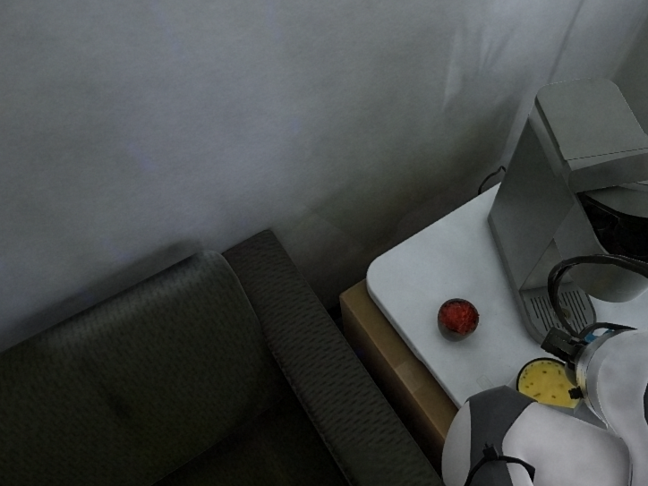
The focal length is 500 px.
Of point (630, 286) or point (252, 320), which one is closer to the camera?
point (630, 286)

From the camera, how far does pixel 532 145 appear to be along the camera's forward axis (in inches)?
25.89

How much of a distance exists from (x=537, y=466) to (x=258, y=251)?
2.281 ft

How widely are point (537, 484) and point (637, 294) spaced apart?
0.36 meters

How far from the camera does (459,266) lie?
83.9 centimetres

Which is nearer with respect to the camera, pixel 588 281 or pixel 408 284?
pixel 588 281

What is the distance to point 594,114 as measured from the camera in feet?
1.99

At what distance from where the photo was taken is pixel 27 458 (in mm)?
717

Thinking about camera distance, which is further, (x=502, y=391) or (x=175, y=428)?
(x=175, y=428)

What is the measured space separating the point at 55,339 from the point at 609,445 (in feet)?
2.35

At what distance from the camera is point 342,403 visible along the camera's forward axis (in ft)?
2.58

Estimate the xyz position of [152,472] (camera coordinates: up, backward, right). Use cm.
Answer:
(-39.0, -85.5, -28.8)

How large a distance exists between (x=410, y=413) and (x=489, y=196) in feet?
1.38

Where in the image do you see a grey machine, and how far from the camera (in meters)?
(605,188), 0.510 meters

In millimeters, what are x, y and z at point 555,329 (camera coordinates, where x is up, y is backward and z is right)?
(-93, -512, 247)

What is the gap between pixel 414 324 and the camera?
0.79 meters

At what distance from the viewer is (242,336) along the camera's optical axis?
2.688 feet

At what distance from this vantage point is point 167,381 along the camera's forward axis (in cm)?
77.1

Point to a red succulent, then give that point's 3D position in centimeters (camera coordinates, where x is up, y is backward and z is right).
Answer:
[457,311], at (-10.2, -72.9, 20.0)
